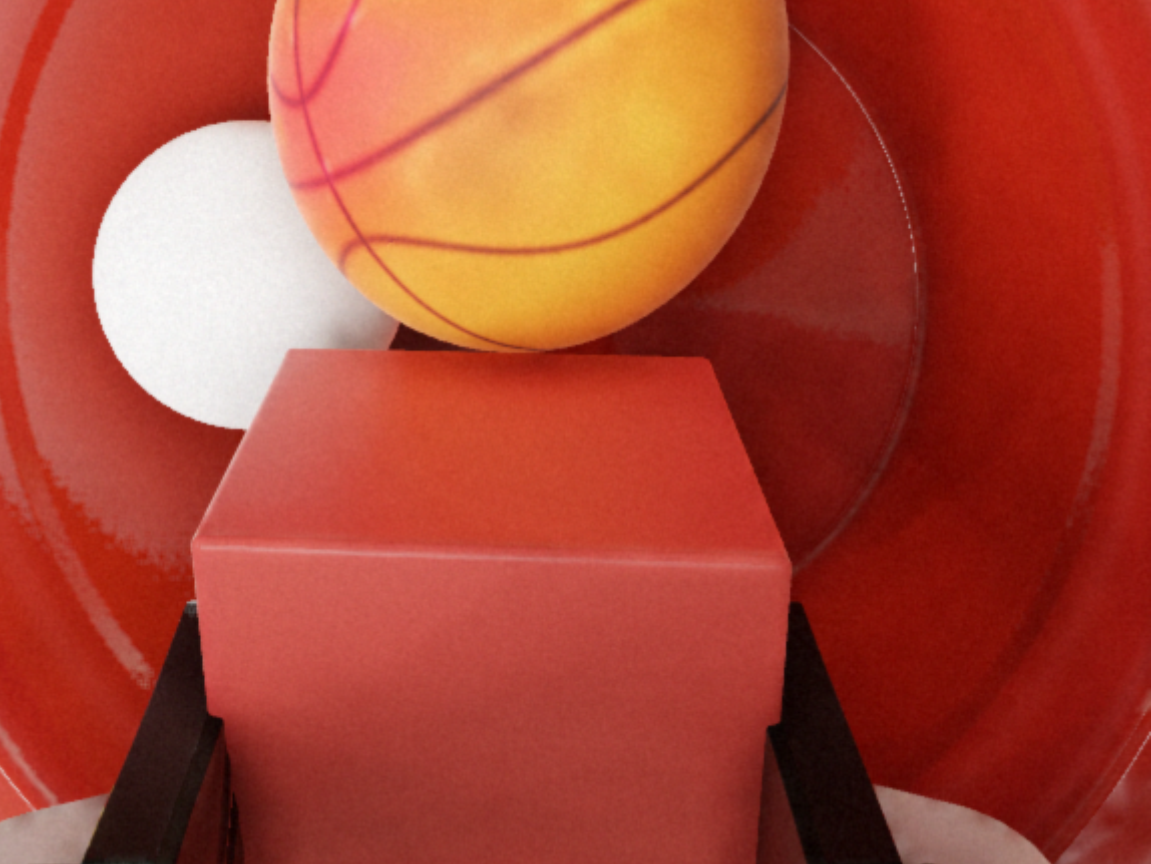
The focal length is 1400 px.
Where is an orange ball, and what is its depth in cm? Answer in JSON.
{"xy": [512, 87], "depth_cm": 12.7}
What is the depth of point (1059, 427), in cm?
14.2
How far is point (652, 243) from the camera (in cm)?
13.8
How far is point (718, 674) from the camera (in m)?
0.111
